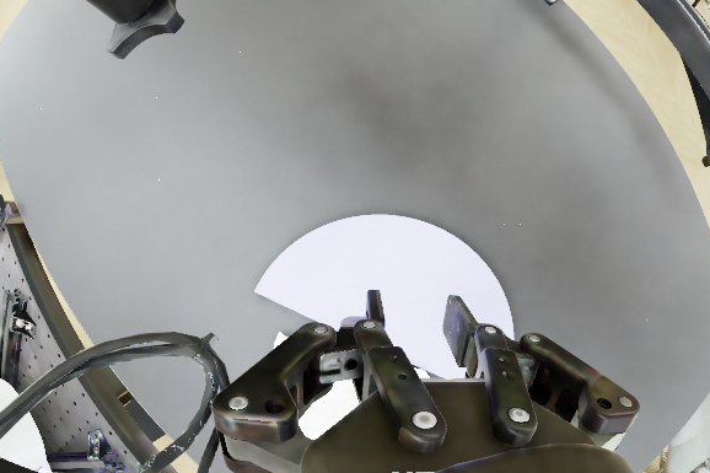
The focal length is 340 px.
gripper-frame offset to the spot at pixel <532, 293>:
right: 13.7 cm, then down: 3.6 cm, then forward: 11.4 cm
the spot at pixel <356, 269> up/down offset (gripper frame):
down: 1.8 cm
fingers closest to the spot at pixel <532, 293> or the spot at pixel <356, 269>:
the spot at pixel <356, 269>
